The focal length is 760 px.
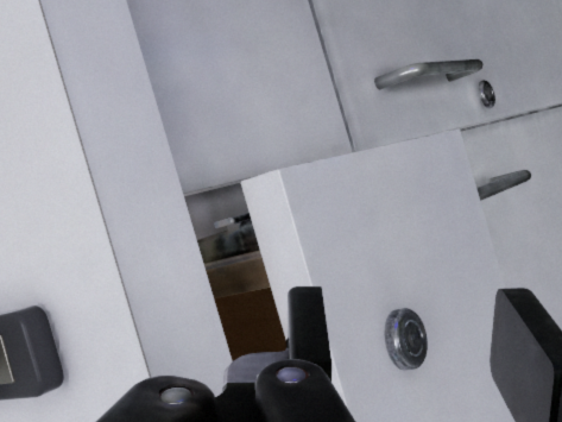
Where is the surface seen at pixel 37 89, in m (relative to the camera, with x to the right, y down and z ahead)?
(-0.081, -0.040, 0.252)

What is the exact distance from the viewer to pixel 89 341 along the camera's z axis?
0.260 m

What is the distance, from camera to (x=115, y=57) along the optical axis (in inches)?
10.33

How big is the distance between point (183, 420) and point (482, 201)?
0.439 meters

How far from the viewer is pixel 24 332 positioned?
0.261m

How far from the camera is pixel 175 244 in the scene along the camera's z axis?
26.5 centimetres

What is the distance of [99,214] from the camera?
0.802 ft

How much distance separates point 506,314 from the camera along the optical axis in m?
0.160

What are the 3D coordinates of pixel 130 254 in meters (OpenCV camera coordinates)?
(-0.049, 0.014, 0.249)

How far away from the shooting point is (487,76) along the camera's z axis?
59.0 cm

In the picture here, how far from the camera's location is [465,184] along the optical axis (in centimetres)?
37.6

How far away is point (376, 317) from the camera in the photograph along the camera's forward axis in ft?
0.948

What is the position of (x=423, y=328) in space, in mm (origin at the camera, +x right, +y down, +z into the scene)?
(57, 47, 303)
